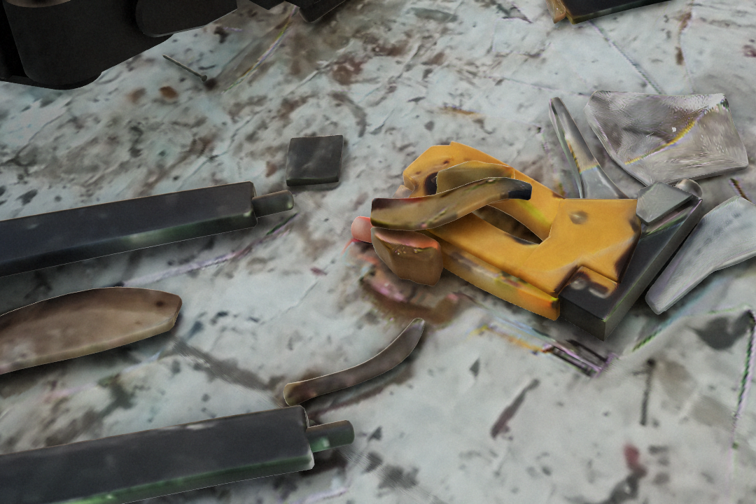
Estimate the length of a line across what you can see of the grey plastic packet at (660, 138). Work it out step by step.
Physical span ≈ 9.5 cm
Edges: (597, 137), (741, 141)
Span in pixels = √((741 − 597)² + (141 − 137)²) = 144 px
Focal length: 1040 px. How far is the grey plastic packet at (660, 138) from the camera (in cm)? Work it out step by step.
Depth = focal length × physical span / span in pixels = 1040 × 9.5 / 144 = 68.6 cm
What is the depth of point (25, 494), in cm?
54.3
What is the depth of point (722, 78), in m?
0.74
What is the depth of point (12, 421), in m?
0.61
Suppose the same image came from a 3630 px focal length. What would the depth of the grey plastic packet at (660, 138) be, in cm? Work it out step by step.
Depth = focal length × physical span / span in pixels = 3630 × 9.5 / 144 = 239.5 cm
